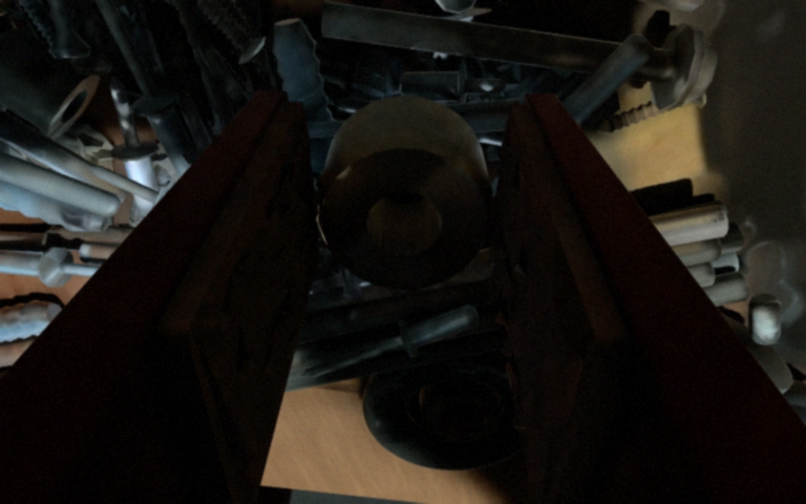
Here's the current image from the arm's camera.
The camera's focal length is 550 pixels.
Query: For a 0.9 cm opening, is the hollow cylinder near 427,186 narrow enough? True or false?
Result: false
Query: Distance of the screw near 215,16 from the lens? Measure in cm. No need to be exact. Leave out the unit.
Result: 9
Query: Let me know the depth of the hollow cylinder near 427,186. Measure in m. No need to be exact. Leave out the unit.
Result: 0.06
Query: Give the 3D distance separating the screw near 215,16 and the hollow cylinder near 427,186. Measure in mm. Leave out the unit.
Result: 52
